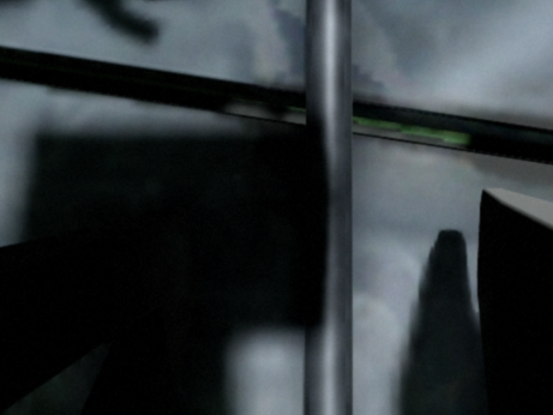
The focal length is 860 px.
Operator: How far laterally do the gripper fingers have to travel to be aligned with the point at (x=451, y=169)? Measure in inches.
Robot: Right: 0.7 inches.
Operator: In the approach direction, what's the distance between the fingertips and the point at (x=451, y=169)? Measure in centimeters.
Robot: 2.3 centimeters.
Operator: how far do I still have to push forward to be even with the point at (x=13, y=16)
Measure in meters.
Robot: 0.035 meters.
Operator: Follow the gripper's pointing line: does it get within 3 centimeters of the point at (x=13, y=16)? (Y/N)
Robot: N.
